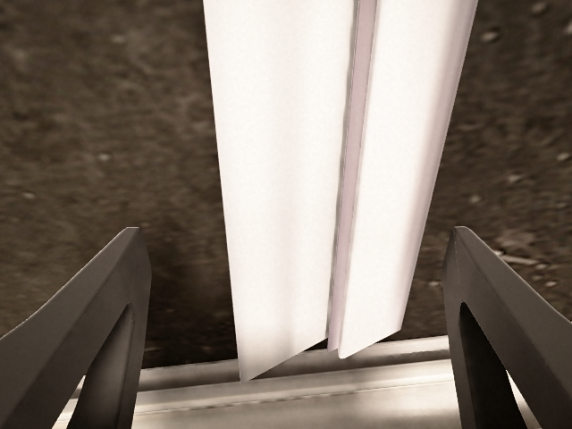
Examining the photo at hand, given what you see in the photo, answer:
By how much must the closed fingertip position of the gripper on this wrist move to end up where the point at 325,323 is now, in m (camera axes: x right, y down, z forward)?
(0.007, 0.019, 0.021)

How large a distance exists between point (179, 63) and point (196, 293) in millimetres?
104

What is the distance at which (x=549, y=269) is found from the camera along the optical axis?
23.3 centimetres

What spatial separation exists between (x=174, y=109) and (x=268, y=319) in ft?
0.24

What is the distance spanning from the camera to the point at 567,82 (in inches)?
6.84

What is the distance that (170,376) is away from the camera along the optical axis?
0.929 ft

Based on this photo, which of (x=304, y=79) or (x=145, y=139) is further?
(x=145, y=139)

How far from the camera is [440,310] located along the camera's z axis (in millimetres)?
251

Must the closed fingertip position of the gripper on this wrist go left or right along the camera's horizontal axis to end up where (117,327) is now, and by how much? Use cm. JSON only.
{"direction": "left", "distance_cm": 3.4}

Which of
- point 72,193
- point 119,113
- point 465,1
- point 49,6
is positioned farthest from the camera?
point 72,193

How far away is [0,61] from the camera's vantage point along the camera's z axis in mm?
170

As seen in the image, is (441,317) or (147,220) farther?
(441,317)

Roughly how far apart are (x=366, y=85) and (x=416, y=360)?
0.674 ft

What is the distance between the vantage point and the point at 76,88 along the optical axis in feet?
0.58

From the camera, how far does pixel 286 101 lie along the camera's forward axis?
0.330ft

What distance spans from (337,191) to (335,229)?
0.034 feet

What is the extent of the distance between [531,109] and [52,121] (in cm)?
14.4

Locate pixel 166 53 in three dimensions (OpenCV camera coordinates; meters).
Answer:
(-0.033, -0.044, 0.168)

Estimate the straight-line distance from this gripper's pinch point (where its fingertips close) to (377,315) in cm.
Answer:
2.4

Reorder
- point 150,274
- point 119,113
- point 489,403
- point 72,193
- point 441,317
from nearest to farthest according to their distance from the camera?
point 489,403, point 150,274, point 119,113, point 72,193, point 441,317

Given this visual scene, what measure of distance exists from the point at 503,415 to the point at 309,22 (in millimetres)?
75

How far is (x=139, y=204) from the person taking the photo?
0.21 m

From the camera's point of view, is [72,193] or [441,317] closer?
[72,193]

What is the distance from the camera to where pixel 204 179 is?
0.20 m

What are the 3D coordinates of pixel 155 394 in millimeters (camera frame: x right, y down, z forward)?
(-57, 79, 267)

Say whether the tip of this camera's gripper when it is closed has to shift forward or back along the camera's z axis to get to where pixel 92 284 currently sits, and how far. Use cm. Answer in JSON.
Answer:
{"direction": "back", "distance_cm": 2.7}

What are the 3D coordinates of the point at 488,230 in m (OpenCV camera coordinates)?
(0.073, 0.006, 0.217)
